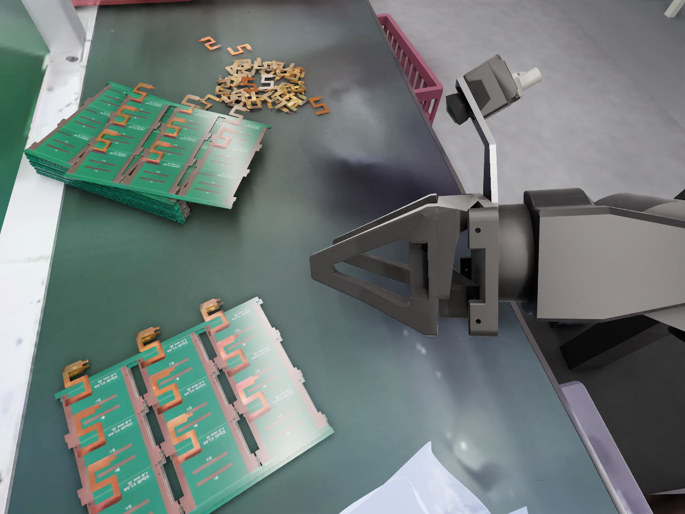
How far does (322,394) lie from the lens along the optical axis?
280 millimetres

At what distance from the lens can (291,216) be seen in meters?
0.364

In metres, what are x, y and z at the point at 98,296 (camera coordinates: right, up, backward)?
(-0.192, -0.031, -0.308)

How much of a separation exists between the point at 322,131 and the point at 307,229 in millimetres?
133

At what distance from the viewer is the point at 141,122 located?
374 millimetres

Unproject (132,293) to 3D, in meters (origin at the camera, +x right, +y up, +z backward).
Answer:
(-0.167, -0.029, -0.312)

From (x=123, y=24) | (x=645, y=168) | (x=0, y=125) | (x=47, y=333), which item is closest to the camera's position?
(x=47, y=333)

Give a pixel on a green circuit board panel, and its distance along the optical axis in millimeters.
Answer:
[127,134], 364 millimeters

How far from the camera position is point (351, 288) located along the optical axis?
0.223 m

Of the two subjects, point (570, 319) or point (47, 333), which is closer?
point (570, 319)

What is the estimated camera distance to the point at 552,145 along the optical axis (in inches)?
62.46

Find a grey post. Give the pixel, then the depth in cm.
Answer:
[63,26], 44.7 cm

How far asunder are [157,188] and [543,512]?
371 millimetres

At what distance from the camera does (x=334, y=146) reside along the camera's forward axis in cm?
41.7

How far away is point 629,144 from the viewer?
162.3cm

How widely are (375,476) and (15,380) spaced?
0.253 m

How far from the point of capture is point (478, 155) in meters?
1.526

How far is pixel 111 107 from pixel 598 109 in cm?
198.5

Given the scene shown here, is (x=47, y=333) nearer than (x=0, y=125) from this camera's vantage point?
Yes
